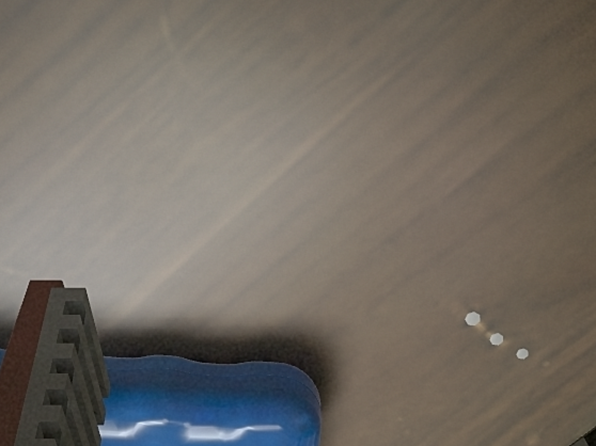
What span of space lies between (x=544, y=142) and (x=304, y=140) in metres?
0.06

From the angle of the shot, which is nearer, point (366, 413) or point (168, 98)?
point (168, 98)

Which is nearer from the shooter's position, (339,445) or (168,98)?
(168,98)

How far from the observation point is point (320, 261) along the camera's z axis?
242mm

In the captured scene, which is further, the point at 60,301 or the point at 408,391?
the point at 408,391

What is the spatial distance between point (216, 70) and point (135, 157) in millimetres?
29

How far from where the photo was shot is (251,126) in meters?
0.23

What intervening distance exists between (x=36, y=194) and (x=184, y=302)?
4.5 centimetres

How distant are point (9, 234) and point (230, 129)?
0.201 feet

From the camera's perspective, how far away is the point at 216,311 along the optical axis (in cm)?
24.8

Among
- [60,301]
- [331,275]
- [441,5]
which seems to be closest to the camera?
[60,301]

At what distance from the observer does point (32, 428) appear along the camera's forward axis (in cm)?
10.1

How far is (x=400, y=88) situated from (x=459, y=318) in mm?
62

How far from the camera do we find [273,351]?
25.2 cm

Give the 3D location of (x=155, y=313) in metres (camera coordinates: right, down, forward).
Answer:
(-0.036, 0.023, 0.248)

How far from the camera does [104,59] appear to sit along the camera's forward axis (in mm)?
224

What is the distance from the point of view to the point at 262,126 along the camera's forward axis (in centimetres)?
23.0

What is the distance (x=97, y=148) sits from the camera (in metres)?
0.23

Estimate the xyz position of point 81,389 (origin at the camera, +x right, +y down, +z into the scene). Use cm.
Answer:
(-2.5, 1.9, 11.2)

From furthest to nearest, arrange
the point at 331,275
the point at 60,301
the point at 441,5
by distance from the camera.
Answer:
the point at 331,275, the point at 441,5, the point at 60,301

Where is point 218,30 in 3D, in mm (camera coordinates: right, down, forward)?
(-18, -44, 221)

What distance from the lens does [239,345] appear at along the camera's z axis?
9.89 inches

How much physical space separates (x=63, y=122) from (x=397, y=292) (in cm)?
9.1
